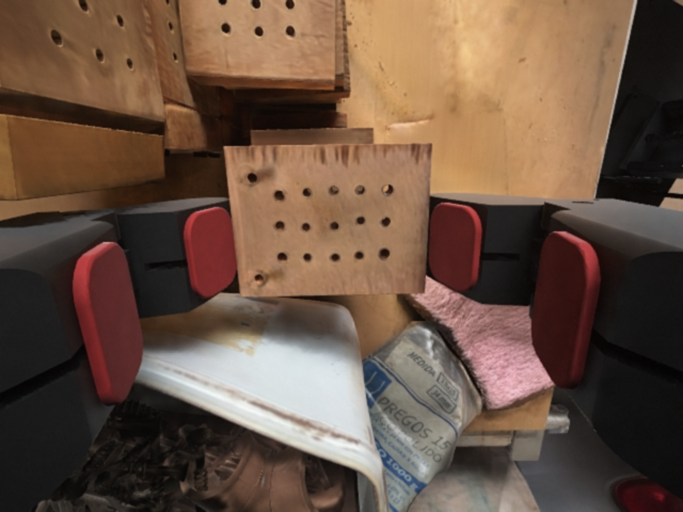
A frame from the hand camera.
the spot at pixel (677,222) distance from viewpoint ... 2.8 inches
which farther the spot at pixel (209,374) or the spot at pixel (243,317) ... The spot at pixel (243,317)
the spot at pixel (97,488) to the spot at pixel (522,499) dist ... 18.8 inches
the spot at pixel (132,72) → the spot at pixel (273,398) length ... 5.2 inches
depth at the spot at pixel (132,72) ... 4.6 inches
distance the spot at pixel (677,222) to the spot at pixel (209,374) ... 6.0 inches
